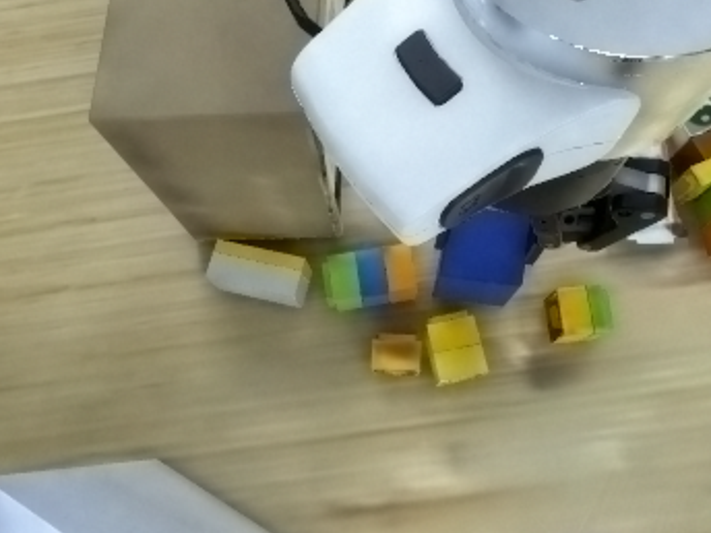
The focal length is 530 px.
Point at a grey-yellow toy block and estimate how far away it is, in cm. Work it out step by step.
Pixel: (246, 263)
Endpoints: (210, 262), (307, 283)
Size in the image = √((307 − 210)² + (283 − 262)²) = 99 px
Physical size ≈ 6.8 cm
Depth = focal length × physical size ÷ size in the image = 530 × 6.8 ÷ 99 = 36.4 cm
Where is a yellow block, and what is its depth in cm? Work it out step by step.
Pixel: (468, 358)
Endpoints: (446, 314), (462, 379)
Size in the image = √((462 − 446)² + (379 − 314)²) = 67 px
Physical size ≈ 4.4 cm
Depth = focal length × physical size ÷ size in the image = 530 × 4.4 ÷ 67 = 34.8 cm
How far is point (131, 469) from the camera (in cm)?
31.9
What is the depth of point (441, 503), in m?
0.355
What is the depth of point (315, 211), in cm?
35.2
